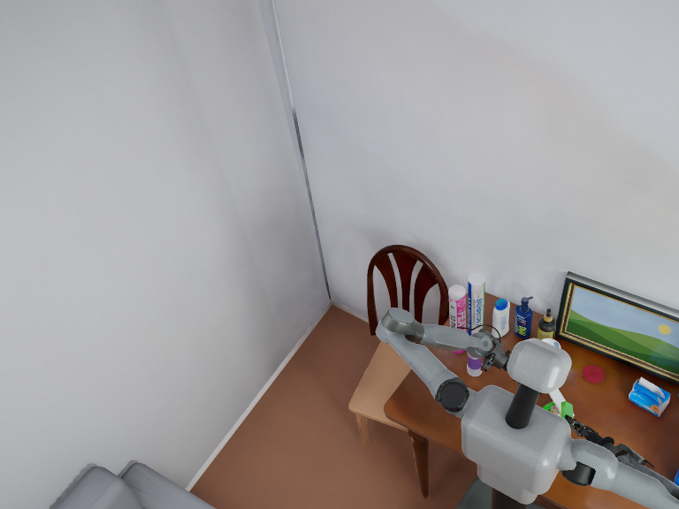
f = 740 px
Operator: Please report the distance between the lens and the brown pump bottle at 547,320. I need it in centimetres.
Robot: Somewhere near 309 cm.
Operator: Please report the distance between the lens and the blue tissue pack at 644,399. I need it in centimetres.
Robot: Somewhere near 291 cm.
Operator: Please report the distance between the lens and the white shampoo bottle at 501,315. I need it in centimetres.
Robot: Somewhere near 315 cm.
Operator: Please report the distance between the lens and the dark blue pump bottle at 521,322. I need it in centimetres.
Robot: Somewhere near 316 cm.
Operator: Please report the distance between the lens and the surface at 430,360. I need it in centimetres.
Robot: Somewhere near 248 cm.
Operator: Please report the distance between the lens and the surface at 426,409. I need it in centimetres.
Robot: Somewhere near 306 cm.
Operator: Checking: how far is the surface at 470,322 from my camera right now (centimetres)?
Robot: Roughly 317 cm.
